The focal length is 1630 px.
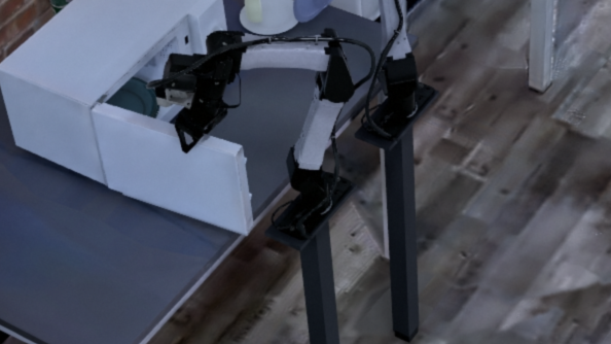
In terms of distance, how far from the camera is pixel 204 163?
3440 mm

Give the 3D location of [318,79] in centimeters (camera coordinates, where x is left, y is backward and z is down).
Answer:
(-2.7, -337.2, -19.0)

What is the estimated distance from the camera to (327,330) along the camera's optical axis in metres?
3.836

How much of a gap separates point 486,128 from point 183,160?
1648 mm

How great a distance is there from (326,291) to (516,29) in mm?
1761

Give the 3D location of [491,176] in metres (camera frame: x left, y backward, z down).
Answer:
(-0.541, -4.754, 0.013)

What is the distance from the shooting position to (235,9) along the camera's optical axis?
4.150 metres

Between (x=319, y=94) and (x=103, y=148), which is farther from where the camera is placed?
(x=103, y=148)

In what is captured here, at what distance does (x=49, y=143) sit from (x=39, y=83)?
179 millimetres

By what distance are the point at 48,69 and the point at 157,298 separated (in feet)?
1.900

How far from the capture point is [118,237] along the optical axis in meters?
3.596

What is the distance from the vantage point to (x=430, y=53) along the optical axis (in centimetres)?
517.4

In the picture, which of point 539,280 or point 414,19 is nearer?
point 539,280

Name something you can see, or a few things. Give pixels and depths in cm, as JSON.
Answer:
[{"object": "pale yellow block", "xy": [253, 13], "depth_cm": 406.1}, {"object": "white round plate", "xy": [279, 14], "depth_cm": 411.5}]

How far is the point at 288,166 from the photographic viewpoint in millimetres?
3512

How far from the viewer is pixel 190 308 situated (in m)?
4.468

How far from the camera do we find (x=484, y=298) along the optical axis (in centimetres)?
442.0

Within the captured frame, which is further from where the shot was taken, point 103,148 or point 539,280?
point 539,280
